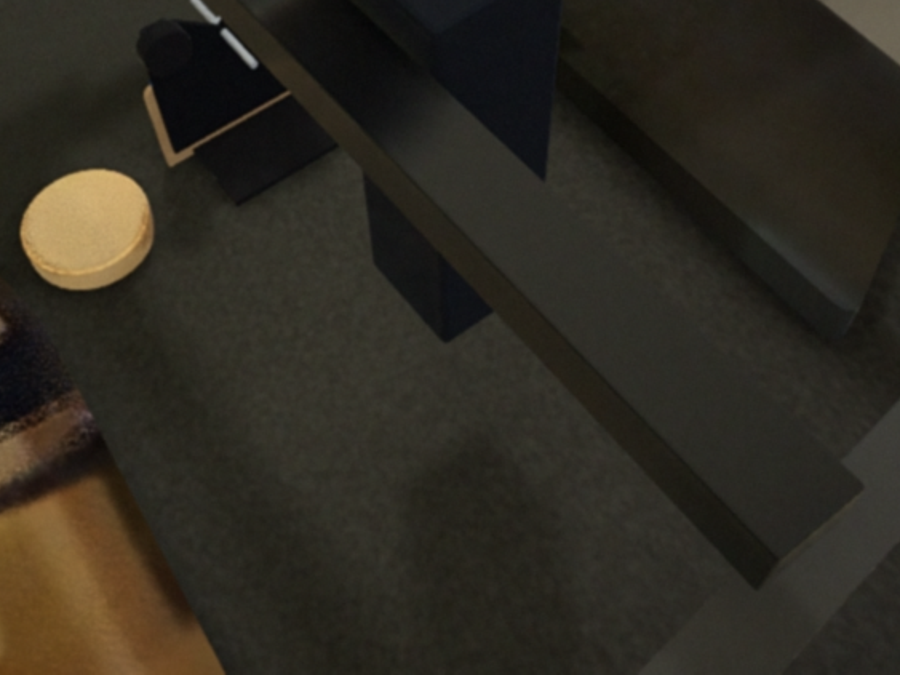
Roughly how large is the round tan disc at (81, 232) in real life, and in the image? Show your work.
Physical size ≈ 6.1 cm
Edges: (30, 259), (146, 200)
Apparent size = sqrt((146 - 30)^2 + (259 - 200)^2) = 130 px
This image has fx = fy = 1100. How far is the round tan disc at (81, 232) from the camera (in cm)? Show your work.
Distance = focal length * physical size / apparent size = 1100 * 6.1 / 130 = 51.6 cm
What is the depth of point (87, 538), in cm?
42.8
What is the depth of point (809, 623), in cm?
23.8
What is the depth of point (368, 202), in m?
0.38
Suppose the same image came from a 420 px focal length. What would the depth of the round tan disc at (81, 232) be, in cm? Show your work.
Distance = focal length * physical size / apparent size = 420 * 6.1 / 130 = 19.7 cm
